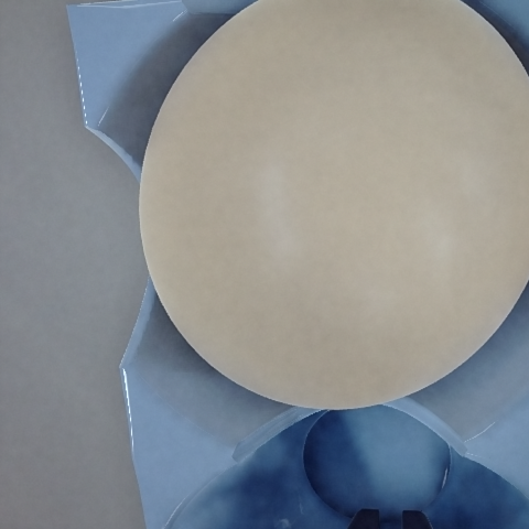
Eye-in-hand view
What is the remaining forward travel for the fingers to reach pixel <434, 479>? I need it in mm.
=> 12 millimeters
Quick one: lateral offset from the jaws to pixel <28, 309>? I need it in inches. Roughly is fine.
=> 2 inches left
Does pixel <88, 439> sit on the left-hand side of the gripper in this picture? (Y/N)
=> Y
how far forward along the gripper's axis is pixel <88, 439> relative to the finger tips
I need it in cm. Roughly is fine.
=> 1 centimeter
